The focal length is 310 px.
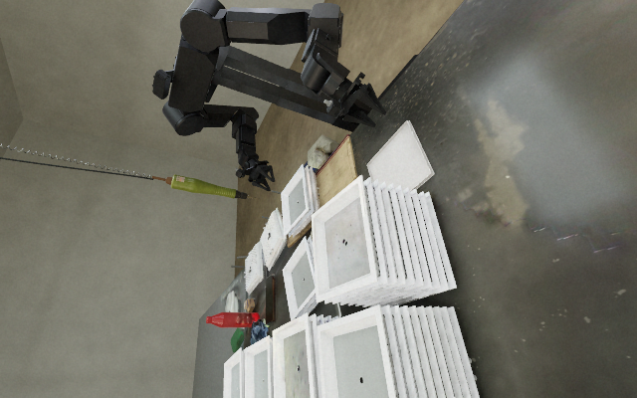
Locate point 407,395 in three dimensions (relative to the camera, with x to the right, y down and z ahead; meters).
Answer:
(0.128, 0.284, 0.451)

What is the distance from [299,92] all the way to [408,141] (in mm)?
668

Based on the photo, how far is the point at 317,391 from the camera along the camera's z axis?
0.622m

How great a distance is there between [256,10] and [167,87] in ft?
1.214

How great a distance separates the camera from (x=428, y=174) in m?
0.706

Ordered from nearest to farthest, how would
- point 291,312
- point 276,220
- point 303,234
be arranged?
1. point 291,312
2. point 303,234
3. point 276,220

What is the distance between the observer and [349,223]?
633 mm

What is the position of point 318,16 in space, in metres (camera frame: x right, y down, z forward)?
(-0.001, -0.474, 0.811)

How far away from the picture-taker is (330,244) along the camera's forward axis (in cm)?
68.2

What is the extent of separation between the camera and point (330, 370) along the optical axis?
0.588 m

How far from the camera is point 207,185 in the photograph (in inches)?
39.84

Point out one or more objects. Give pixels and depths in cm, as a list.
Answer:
- green power screwdriver (208,189): 101.2 cm

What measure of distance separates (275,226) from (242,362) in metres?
0.533

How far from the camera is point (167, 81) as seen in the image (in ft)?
3.225

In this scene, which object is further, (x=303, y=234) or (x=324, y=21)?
(x=303, y=234)

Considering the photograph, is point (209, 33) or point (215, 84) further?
point (215, 84)

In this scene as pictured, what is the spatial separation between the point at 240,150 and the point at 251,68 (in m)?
0.343

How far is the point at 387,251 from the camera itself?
54.6 cm
